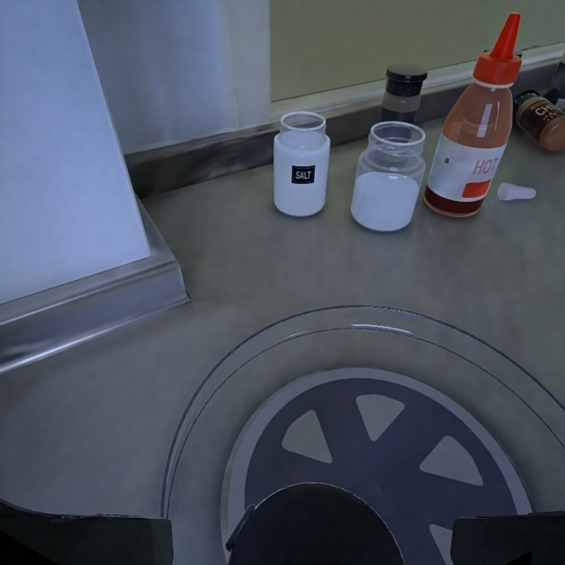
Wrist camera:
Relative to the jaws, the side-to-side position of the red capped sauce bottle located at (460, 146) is 14.6 cm right.
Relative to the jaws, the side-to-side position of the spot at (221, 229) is 6.5 cm left.
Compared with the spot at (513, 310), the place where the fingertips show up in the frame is lower.
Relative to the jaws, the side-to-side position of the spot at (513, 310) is 16.9 cm right.
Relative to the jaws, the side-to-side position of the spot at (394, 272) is 8.6 cm right.
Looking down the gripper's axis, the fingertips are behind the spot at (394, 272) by 24.7 cm.
